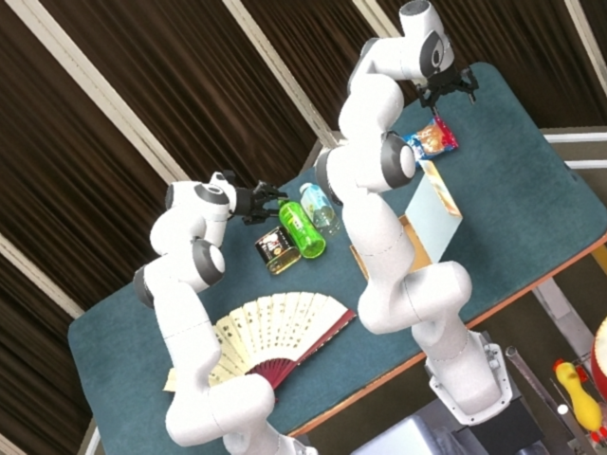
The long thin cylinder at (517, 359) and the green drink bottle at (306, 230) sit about sixty-four centimetres from each other.
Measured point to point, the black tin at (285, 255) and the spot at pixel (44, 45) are eighty-three centimetres apart.
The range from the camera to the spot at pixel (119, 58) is three hundred eighty-six centimetres.
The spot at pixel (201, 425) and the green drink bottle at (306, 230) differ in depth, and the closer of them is the spot at pixel (201, 425).
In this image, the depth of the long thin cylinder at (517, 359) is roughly three hundred fifty-two centimetres.
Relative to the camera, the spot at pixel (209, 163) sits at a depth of four hundred twenty-five centimetres.
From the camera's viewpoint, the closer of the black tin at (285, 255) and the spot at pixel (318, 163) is the spot at pixel (318, 163).
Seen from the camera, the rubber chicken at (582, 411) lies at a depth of three hundred forty-seven centimetres.
